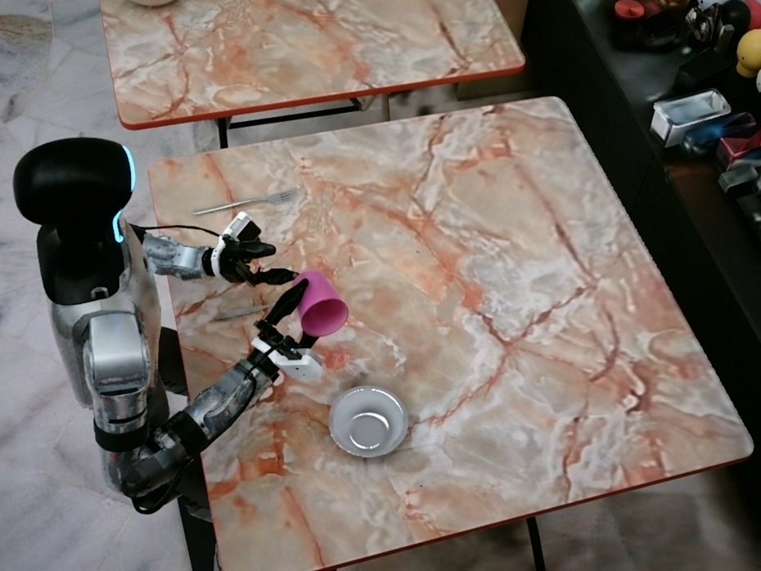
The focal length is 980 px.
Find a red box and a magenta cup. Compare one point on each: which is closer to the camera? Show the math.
Red box: at (736, 152), depth ≈ 218.7 cm
Magenta cup: at (330, 316), depth ≈ 150.4 cm
Compare the depths: 150.4 < 218.7
Closer: magenta cup
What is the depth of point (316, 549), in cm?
146.7
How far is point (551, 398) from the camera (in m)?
1.656
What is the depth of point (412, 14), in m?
2.254
